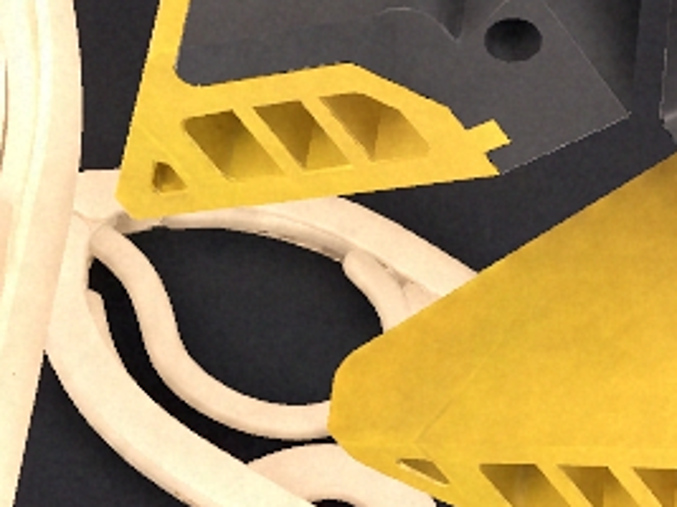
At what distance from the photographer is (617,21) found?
40.4 centimetres

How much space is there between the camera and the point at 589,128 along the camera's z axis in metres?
0.400

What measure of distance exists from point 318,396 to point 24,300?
24.1 cm

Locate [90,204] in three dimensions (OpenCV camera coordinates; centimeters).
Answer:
(-5.0, -1.0, 74.8)

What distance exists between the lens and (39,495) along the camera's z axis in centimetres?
71.6

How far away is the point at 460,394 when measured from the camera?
465 mm

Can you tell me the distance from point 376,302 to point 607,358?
0.287m

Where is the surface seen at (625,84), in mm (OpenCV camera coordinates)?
(31, -18, 400)

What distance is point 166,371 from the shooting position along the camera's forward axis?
0.727 m

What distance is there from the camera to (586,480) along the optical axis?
45.8 centimetres

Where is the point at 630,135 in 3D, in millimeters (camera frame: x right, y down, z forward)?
(60, -24, 778)

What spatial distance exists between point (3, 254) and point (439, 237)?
0.266 metres

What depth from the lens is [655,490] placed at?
1.475ft

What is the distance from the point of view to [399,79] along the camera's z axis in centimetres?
40.0

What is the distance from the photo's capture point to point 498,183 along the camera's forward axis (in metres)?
0.768

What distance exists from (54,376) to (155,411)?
0.027 metres

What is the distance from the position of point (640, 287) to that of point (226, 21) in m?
0.076
